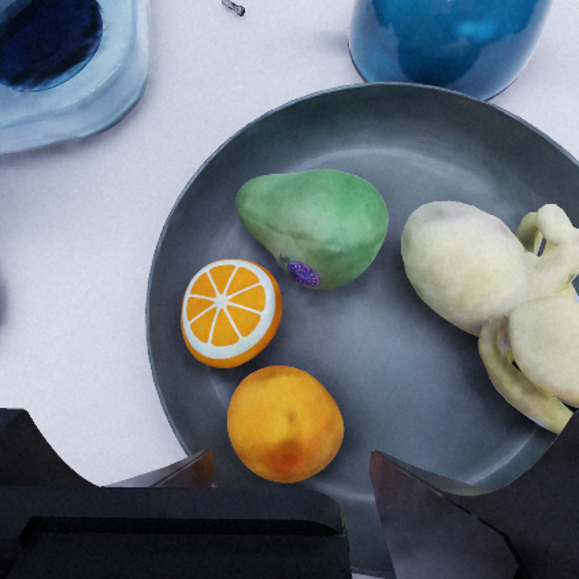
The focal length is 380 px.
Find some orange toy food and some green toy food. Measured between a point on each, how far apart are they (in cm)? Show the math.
Orange toy food: pixel (281, 422), depth ≈ 16.9 cm
Green toy food: pixel (331, 252), depth ≈ 18.0 cm
Gap in the image plane ≈ 7.9 cm
Depth gap = 18.0 − 16.9 = 1.1 cm
Distance = √(gap in the image plane² + depth gap²) = √(7.9² + 1.1²) = 8.0 cm
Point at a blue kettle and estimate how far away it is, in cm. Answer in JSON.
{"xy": [459, 23], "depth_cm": 20.4}
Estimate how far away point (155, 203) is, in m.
0.262
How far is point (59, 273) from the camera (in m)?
0.257
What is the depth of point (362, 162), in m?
0.246
